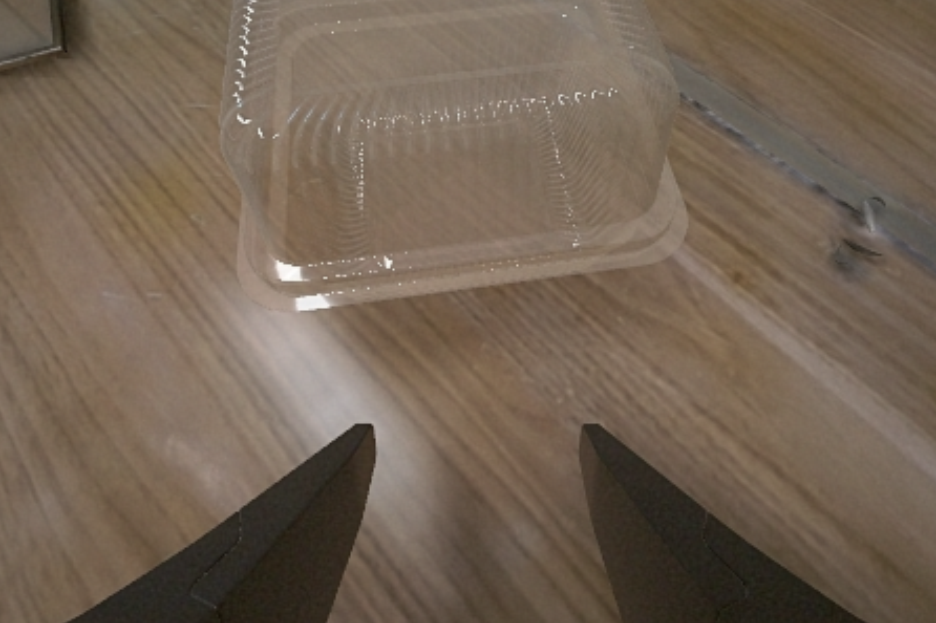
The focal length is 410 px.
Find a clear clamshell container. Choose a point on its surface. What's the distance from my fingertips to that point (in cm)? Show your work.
Where the fingertips would meet: at (477, 443), depth ~ 10.2 cm
Clear clamshell container: at (338, 89), depth ~ 8.6 cm
Forward = object depth - fingertip depth = 8.6 - 10.2 = -1.6 cm
Right of the fingertips ~ -2.9 cm
Down from the fingertips ~ -8.0 cm
Total distance = sqrt(forward**2 + right**2 + down**2) = sqrt((-1.6)**2 + (-2.9)**2 + (-8.0)**2) = 8.7 cm
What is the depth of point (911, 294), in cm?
16.2
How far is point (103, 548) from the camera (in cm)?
13.0
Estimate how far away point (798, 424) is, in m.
0.144
